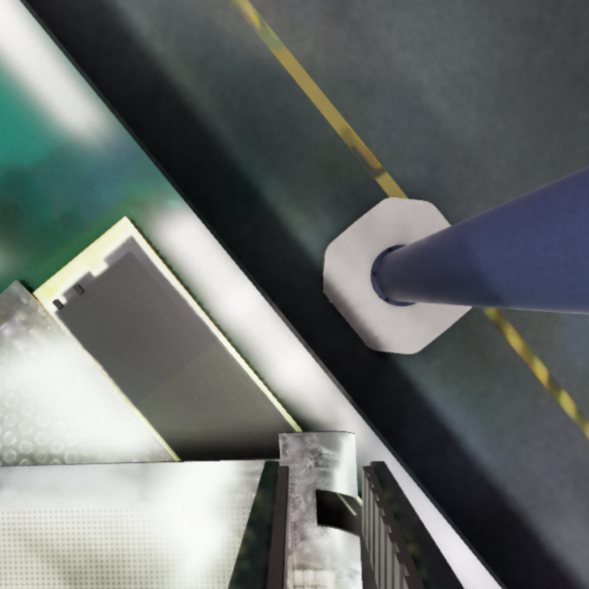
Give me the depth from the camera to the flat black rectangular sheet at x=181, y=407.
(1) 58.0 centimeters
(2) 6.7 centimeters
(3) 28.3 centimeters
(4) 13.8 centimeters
4

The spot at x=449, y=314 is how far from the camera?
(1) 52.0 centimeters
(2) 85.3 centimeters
2

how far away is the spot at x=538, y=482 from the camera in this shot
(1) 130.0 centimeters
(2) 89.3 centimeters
2

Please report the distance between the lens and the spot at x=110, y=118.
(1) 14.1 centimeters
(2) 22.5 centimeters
1

